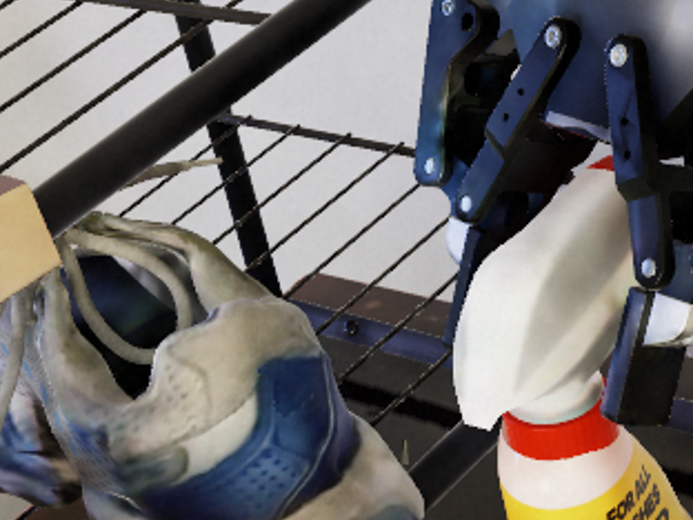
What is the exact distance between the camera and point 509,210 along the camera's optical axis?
0.64 m

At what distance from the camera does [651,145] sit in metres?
0.58

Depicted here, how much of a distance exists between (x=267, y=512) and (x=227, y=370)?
4.9 cm

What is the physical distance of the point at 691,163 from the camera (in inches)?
23.59

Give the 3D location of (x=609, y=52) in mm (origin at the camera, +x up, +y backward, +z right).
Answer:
(56, -585, 70)

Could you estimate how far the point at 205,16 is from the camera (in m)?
0.67

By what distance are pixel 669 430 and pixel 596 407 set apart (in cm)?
36.0

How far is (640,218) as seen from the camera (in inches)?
22.76

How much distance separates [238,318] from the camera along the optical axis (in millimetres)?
637

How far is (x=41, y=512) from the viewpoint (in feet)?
3.32

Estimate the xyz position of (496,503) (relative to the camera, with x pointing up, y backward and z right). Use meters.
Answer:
(-0.106, -0.939, 0.065)

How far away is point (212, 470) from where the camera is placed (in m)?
0.65
